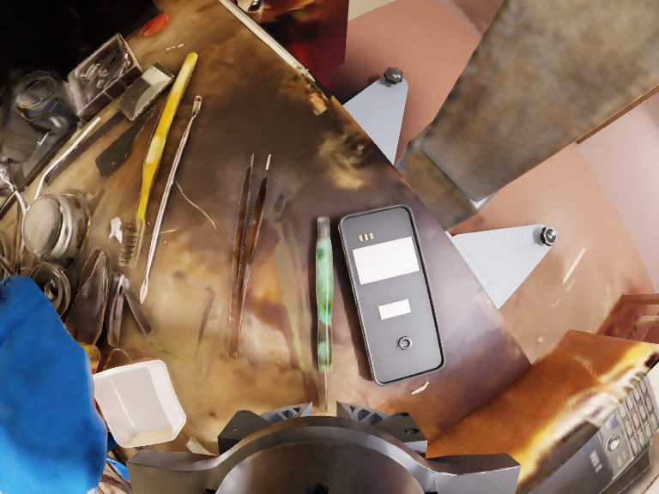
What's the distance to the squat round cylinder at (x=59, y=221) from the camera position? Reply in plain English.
The estimated depth of the squat round cylinder at (x=59, y=221) from the camera is 193 mm.

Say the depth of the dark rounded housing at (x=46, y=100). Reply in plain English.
The dark rounded housing at (x=46, y=100) lies at roughly 189 mm from the camera.

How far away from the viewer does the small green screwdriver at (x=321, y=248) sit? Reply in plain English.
From the lens, the small green screwdriver at (x=321, y=248) is about 206 mm away.

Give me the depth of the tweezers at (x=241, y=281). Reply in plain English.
Relative to the camera, the tweezers at (x=241, y=281) sit at a depth of 211 mm.

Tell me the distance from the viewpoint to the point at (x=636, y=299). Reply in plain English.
As far as I can tell, the point at (x=636, y=299) is 841 mm from the camera.

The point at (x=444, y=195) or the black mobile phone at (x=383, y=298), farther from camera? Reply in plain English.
Of the two, the point at (x=444, y=195) and the black mobile phone at (x=383, y=298), the farther is the point at (x=444, y=195).

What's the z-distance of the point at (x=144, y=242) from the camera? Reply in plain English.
The estimated depth of the point at (x=144, y=242) from the camera is 218 mm.

